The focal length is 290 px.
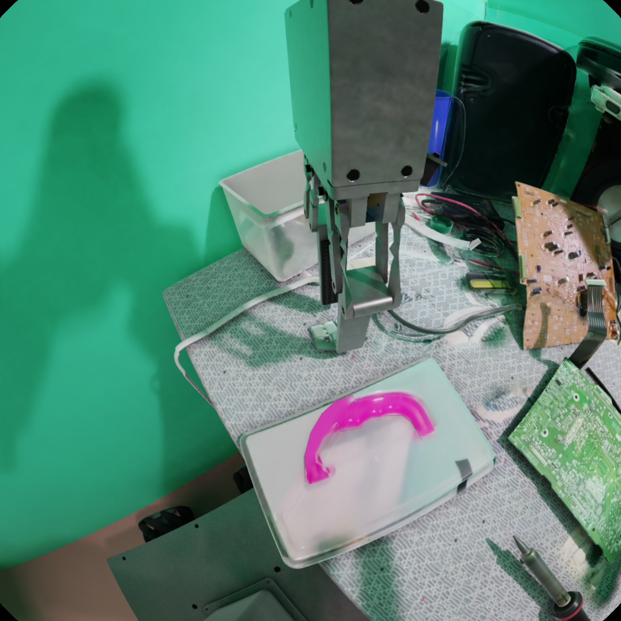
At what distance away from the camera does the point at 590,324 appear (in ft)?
0.583

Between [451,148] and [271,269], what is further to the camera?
[451,148]

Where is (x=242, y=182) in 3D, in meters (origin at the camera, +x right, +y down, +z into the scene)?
(-0.075, -0.142, 0.300)

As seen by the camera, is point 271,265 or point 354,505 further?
point 271,265

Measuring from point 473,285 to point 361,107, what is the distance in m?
0.254

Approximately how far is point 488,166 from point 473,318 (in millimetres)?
280

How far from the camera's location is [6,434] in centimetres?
25.8

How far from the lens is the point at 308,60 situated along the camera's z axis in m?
0.085

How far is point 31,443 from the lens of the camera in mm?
304

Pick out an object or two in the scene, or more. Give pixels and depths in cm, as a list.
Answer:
- green circuit board [590,429]: 16.4 cm
- storage box lid [309,506]: 16.1 cm
- soldering iron [530,561]: 10.9 cm

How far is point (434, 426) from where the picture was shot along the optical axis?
188mm

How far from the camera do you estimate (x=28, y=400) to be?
10.65 inches

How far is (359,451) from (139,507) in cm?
99.5

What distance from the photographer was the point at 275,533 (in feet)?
0.516

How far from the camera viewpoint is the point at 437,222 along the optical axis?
0.361 metres

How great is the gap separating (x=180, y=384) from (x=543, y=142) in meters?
0.718

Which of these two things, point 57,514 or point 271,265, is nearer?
point 271,265

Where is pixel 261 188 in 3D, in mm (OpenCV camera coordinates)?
(-57, -141, 319)
